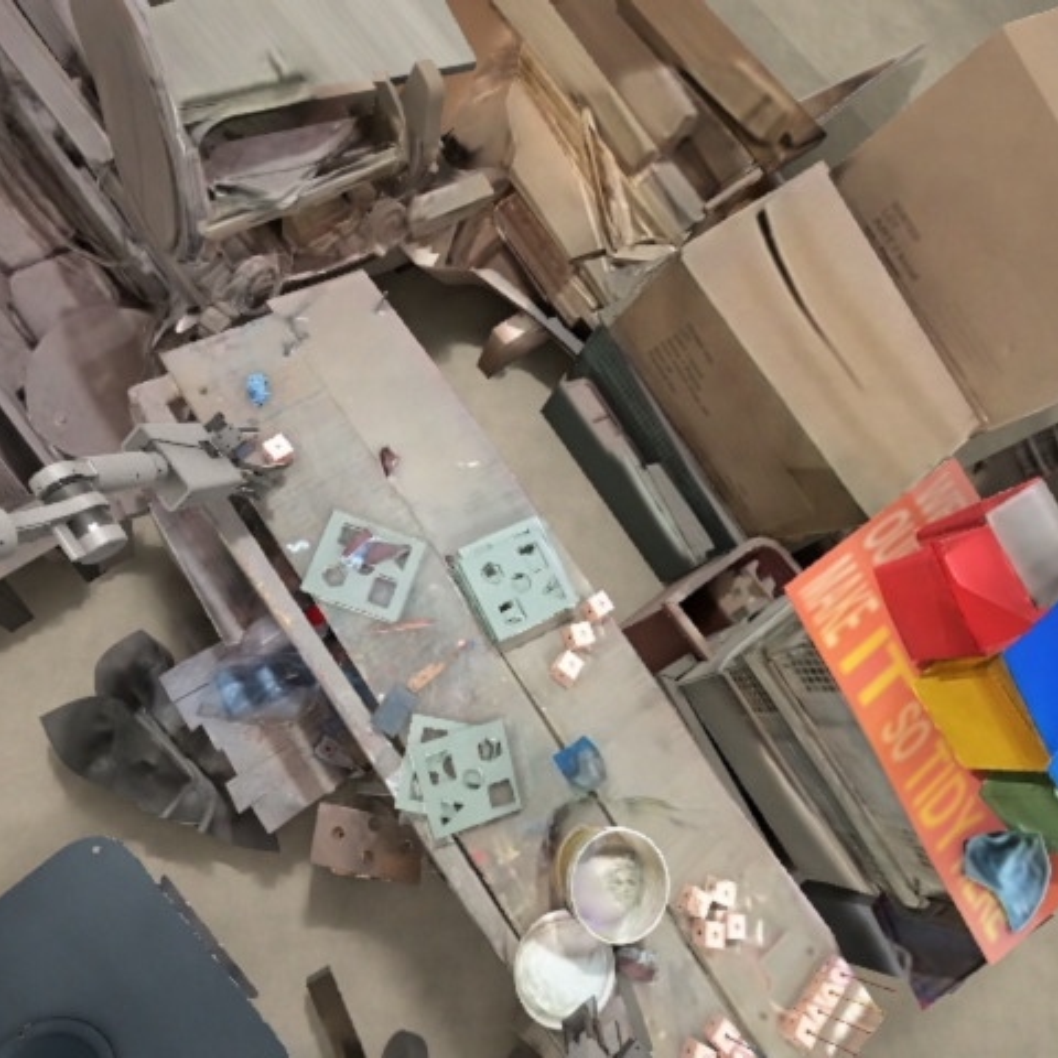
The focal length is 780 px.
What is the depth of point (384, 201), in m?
1.32
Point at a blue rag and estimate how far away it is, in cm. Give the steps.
Location: (1019, 851)
Opposite edges: (988, 888), (1043, 839)
Size in the image = sqrt((1043 - 988)^2 + (888 - 839)^2) = 74 px
Actual size ≈ 9.5 cm
Depth = focal length * actual size / size in the image = 780 * 9.5 / 74 = 100.1 cm
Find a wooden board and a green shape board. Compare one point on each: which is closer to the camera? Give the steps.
Wooden board: pixel (389, 854), depth ≈ 124.8 cm
Green shape board: pixel (481, 812), depth ≈ 100.5 cm
Comparison: 100.5 < 124.8
Answer: green shape board
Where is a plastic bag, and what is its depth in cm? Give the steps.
Location: (283, 695)
Opposite edges: (257, 655), (257, 725)
Size in the image = 725 - 655 = 70 px
Actual size ≈ 11.4 cm
Depth = focal length * actual size / size in the image = 780 * 11.4 / 70 = 127.0 cm
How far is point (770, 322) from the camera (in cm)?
139.4
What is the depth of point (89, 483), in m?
0.76
